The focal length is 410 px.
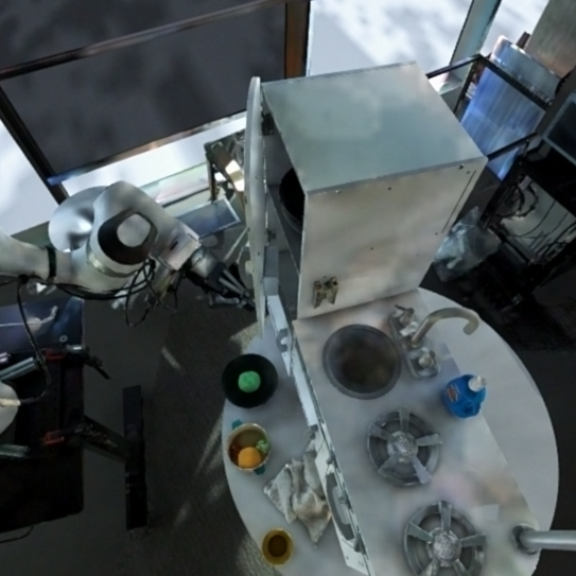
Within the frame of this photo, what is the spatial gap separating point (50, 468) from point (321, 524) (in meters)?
0.693

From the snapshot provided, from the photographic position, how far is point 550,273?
6.325ft

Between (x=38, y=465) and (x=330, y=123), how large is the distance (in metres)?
1.033

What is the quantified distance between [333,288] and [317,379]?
0.629 feet

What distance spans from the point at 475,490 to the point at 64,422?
97.8cm

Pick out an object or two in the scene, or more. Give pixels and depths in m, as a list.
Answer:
- sink basin [369, 356]: 0.907 m
- white pot [255, 436]: 1.191 m
- trolley [575, 167]: 1.793 m
- yellow container [275, 548]: 1.044 m

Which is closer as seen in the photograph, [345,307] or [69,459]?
[345,307]

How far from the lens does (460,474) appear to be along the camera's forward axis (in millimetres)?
732

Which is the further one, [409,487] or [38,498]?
[38,498]

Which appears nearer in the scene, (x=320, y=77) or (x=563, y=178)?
(x=320, y=77)

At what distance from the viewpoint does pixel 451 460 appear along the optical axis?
0.744 m

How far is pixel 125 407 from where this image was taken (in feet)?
6.107

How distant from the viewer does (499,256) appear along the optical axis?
7.262 ft

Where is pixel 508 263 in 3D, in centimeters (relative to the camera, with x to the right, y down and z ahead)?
(118.0, -13.0, 217.5)

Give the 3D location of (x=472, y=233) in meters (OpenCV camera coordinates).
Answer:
(1.018, -0.297, 2.254)

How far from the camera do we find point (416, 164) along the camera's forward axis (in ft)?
1.978

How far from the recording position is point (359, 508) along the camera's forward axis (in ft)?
2.304

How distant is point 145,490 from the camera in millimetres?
1690
